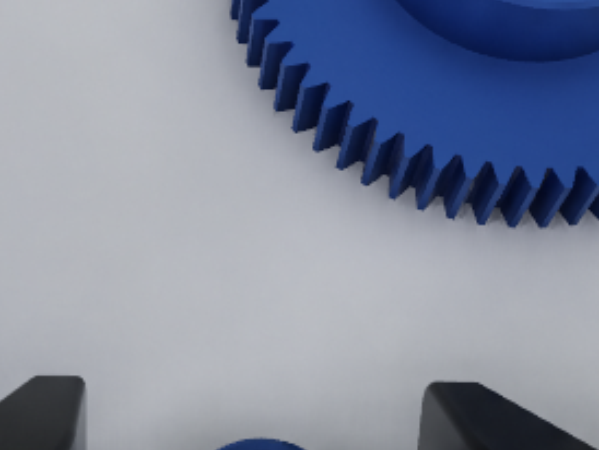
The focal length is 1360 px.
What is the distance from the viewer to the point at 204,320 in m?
0.139

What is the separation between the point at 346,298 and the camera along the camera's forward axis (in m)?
0.142

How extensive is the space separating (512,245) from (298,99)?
0.027 m

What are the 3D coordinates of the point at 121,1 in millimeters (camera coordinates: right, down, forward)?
(-20, -26, 154)

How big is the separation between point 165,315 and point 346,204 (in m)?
0.023

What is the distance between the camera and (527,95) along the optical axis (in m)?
0.143

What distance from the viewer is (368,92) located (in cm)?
14.1

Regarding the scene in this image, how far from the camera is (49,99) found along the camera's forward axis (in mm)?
148

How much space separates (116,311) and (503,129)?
4.3 centimetres

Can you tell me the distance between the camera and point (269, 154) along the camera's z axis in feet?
0.486

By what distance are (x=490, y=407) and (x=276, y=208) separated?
1.98 inches

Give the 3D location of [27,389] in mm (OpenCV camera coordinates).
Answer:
(-20, 12, 99)

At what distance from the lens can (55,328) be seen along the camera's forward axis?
0.137m

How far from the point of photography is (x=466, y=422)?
9.6 cm

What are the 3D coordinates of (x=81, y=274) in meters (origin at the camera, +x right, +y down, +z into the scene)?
(-0.023, 0.005, 0.140)

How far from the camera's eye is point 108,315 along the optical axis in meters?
0.138

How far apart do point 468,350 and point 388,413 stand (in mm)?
11

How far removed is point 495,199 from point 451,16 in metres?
0.019
